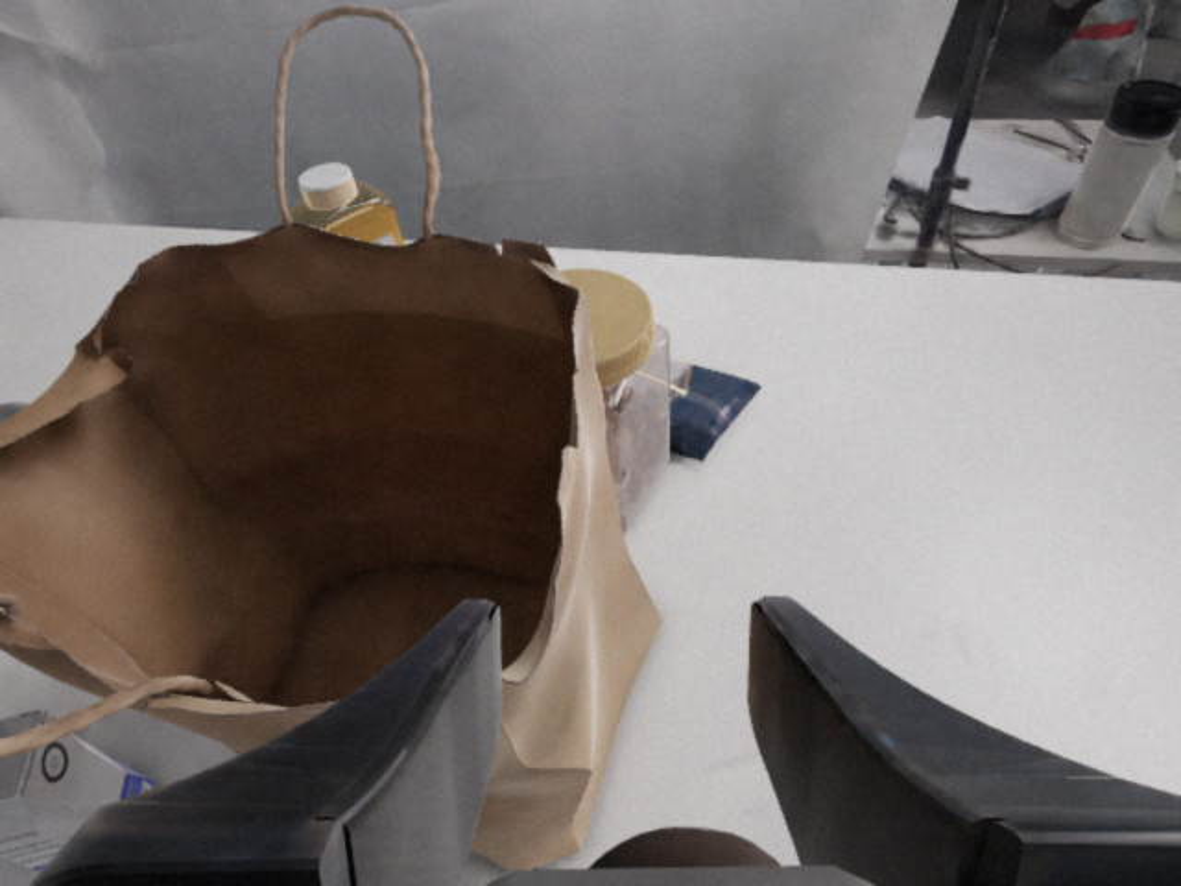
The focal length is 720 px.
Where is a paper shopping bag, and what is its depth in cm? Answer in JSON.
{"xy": [390, 386], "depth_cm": 38.1}
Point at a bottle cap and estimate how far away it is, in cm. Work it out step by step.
Pixel: (333, 196)
Endpoints: (302, 194), (354, 177)
Apparent size = √((354 - 302)² + (194 - 177)²) = 55 px
Actual size ≈ 4.1 cm
Distance from the camera = focal length · actual size / apparent size = 720 · 4.1 / 55 = 53.7 cm
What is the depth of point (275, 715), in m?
0.187
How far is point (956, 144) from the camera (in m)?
0.842
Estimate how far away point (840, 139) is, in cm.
85.8
